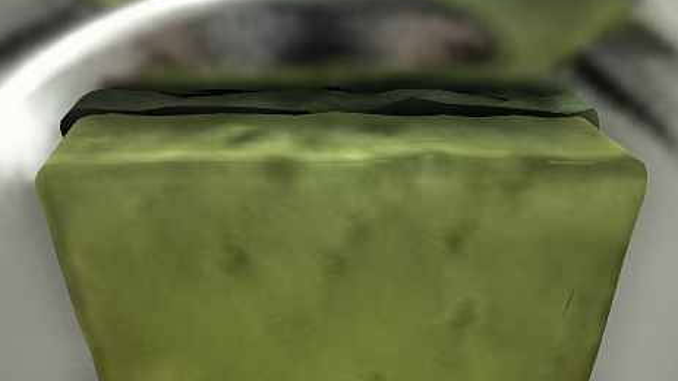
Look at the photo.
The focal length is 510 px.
**Question:** Quick sanity check: the surface at 428,79 more than 100 mm out from the camera?
**Answer:** no

**Question:** Kindly provide the distance between the surface at 520,296 and the surface at 94,150.
**Answer:** roughly 56 mm

**Question:** Estimate the distance from the camera to the surface at 90,371.
**Answer:** roughly 99 mm

**Question:** Checking: how far is the surface at 94,150 from my camera right now?
**Answer:** roughly 60 mm

**Question:** So how far away from us is the surface at 284,49 in this picture?
**Answer:** roughly 72 mm

**Question:** Not the pixel distance, the real one: how far is the surface at 428,79 from the surface at 90,371?
**Answer:** roughly 83 mm

